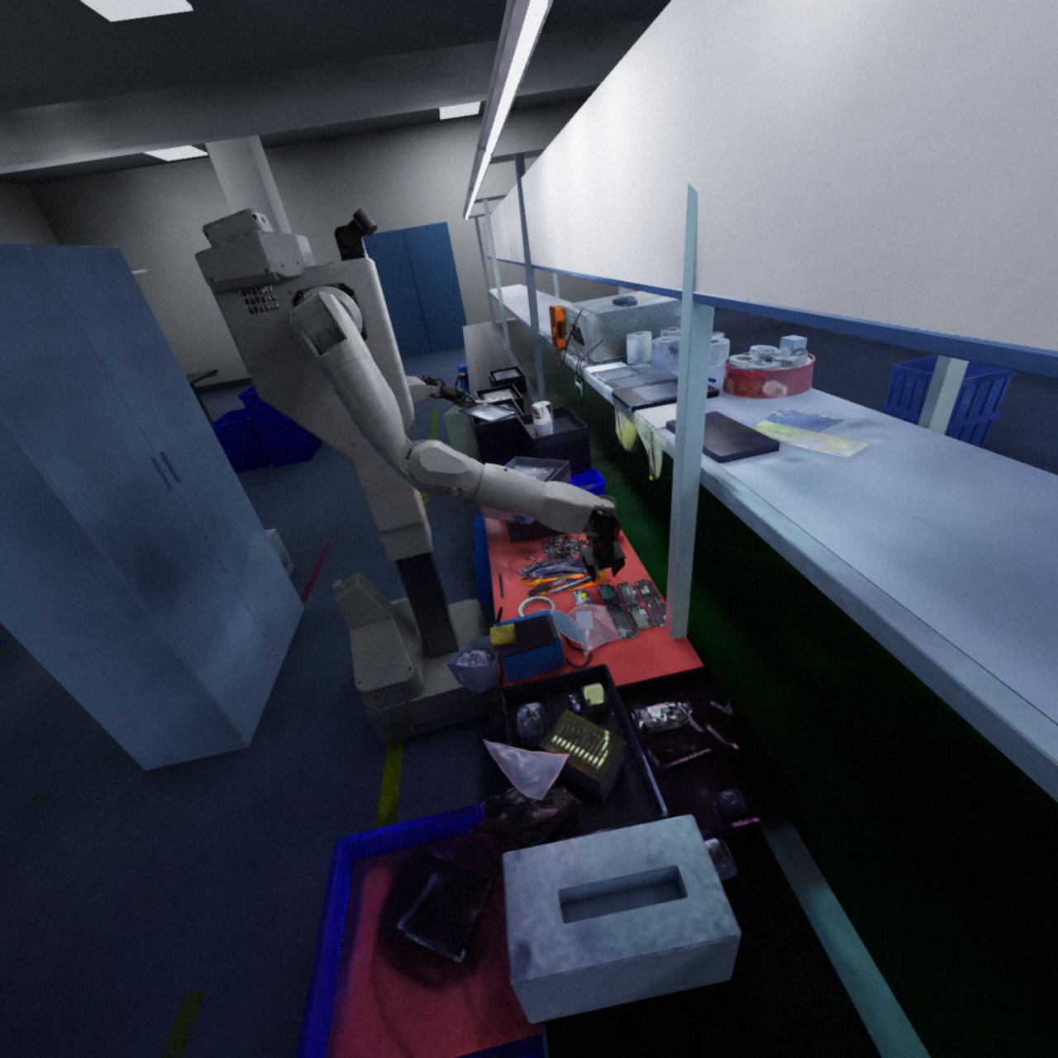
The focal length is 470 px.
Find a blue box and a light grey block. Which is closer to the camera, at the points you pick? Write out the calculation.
Blue box: at (544, 655), depth ≈ 106.0 cm
Light grey block: at (663, 890), depth ≈ 62.2 cm
Compare the depths: 62.2 < 106.0
Closer to the camera: light grey block
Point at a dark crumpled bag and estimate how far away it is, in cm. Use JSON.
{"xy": [556, 808], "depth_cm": 69.0}
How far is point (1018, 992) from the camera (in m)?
0.574
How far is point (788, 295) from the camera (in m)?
0.536
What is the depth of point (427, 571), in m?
1.684
